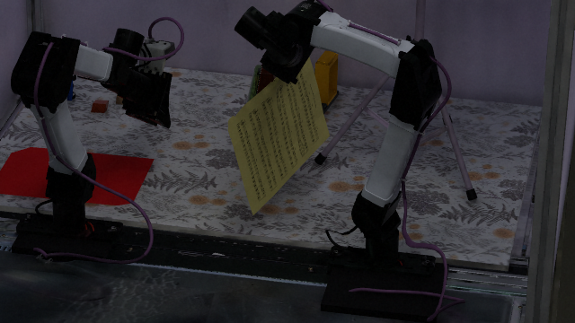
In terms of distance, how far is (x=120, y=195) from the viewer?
399.9cm

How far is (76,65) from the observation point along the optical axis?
395.5 centimetres

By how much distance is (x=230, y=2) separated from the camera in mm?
4723

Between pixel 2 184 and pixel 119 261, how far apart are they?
1.489 ft

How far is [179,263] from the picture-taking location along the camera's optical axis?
4.046m

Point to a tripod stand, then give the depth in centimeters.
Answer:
(365, 102), 435.3 centimeters

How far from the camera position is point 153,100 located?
166.81 inches

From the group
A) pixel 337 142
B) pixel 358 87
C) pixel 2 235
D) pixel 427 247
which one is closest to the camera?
pixel 427 247

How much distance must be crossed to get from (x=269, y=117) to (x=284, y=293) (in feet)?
1.195

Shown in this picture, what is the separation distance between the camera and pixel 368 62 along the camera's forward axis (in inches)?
150.62

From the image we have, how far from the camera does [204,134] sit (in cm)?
453.1

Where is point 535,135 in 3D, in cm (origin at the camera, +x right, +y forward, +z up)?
(52.9, 455.4, 5.5)

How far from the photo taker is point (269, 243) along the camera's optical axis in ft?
13.620

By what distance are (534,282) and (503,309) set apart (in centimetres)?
29.1

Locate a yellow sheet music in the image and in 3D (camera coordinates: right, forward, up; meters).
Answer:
(272, 156), at (-0.029, 4.136, 0.010)

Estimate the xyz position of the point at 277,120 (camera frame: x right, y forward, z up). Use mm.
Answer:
(-20, 4130, 79)

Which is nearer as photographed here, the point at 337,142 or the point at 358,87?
the point at 337,142

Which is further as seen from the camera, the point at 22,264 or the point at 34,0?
the point at 34,0

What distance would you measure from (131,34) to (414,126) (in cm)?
66.4
